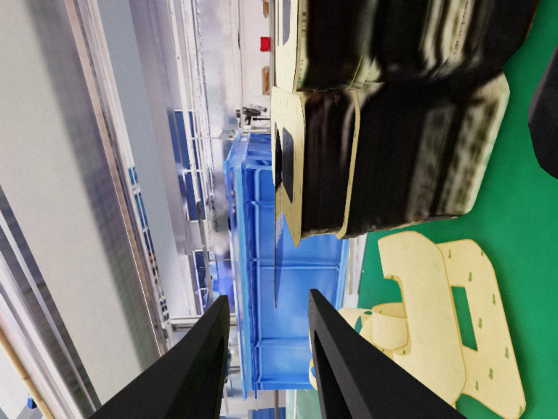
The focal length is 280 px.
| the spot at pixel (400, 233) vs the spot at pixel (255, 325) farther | The spot at pixel (255, 325) |
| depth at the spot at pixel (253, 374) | 52.3 cm |
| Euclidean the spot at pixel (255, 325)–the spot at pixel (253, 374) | 12.2 cm |
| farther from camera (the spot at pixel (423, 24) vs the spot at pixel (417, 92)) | The spot at pixel (417, 92) |
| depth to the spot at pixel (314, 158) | 14.2 cm |
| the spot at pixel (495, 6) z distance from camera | 11.6 cm |
